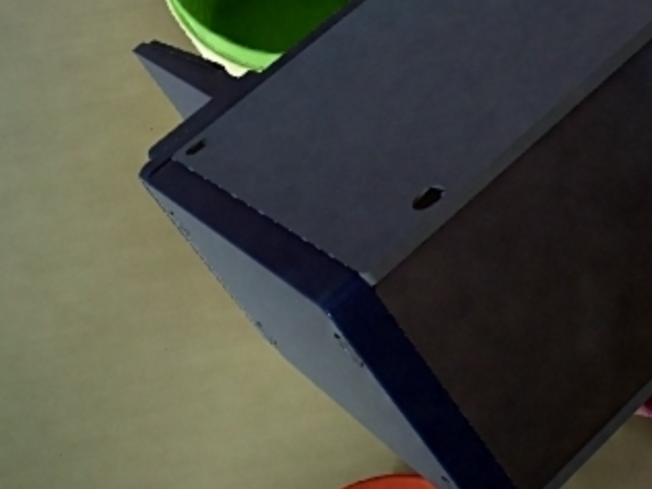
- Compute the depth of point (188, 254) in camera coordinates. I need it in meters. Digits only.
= 0.441
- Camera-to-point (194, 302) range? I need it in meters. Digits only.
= 0.438
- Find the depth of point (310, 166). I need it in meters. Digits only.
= 0.182
